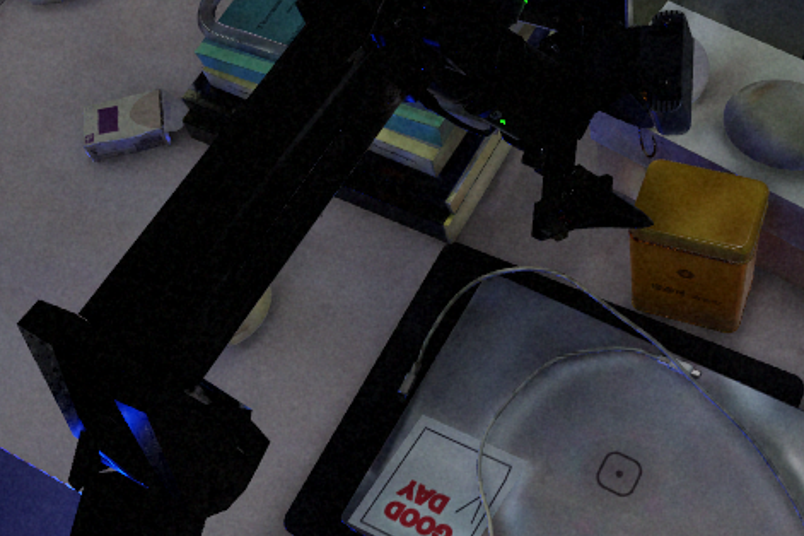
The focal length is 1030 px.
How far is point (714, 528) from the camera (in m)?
0.707
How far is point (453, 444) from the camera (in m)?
0.764
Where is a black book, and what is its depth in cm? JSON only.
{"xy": [449, 227], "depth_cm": 86.3}
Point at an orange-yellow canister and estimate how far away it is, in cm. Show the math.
Location: (707, 296)
Endpoints: (631, 275), (750, 289)
Span in the image = sqrt((750 - 631)**2 + (289 - 275)**2) = 120 px
Real span ~ 9.3 cm
Distance = focal length * real span / span in the image = 1030 * 9.3 / 120 = 79.8 cm
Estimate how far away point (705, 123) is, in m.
0.762
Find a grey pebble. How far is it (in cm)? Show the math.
Location: (782, 113)
Endpoints: (786, 80), (786, 168)
Span in the image = 168 - 80 = 88 px
Real span ~ 6.3 cm
Distance = focal length * real span / span in the image = 1030 * 6.3 / 88 = 73.7 cm
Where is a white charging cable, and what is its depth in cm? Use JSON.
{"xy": [690, 372], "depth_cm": 76.0}
